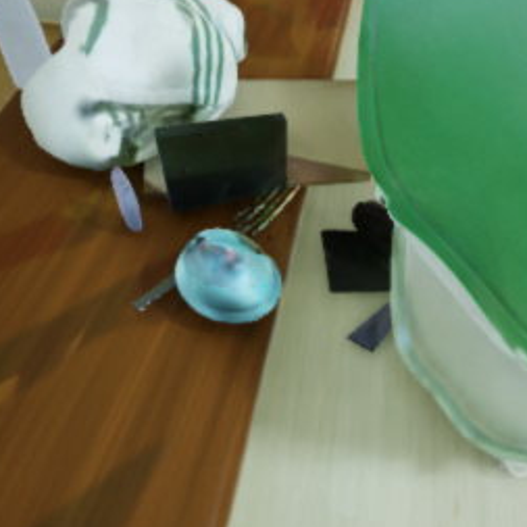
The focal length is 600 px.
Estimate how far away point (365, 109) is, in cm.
37.1
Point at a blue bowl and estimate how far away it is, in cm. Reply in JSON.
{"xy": [253, 288], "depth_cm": 39.4}
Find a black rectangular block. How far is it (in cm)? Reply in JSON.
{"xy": [253, 157], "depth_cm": 47.1}
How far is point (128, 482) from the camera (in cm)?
36.0
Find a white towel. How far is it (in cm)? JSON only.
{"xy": [167, 73], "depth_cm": 49.3}
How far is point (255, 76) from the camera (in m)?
0.62
